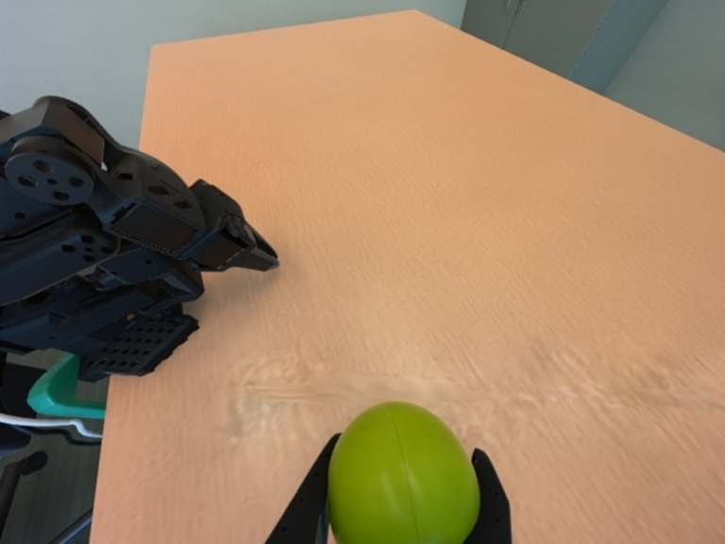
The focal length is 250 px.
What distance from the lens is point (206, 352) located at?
22.1 centimetres

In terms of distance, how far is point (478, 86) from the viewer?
0.512m

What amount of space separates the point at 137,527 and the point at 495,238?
38.9cm

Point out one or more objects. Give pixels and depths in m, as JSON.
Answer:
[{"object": "green ball", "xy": [392, 492], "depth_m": 0.080}]

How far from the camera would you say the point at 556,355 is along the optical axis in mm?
216

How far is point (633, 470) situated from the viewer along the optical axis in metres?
0.173

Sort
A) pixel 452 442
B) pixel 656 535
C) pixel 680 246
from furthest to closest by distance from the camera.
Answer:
pixel 680 246 > pixel 656 535 > pixel 452 442

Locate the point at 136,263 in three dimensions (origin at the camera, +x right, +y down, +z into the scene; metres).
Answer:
(-0.150, -0.005, 0.163)

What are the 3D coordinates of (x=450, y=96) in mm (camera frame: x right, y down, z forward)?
(176, -349, 488)

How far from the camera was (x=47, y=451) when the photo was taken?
78.5 cm

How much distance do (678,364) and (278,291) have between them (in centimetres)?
36.5

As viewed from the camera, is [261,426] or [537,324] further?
[537,324]

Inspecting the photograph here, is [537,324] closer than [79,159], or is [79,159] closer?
[79,159]

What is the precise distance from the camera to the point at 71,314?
17.8cm

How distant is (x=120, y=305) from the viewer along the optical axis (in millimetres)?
190

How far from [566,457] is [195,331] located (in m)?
0.320

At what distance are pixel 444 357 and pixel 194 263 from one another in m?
0.215

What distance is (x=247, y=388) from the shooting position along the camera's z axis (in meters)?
0.205
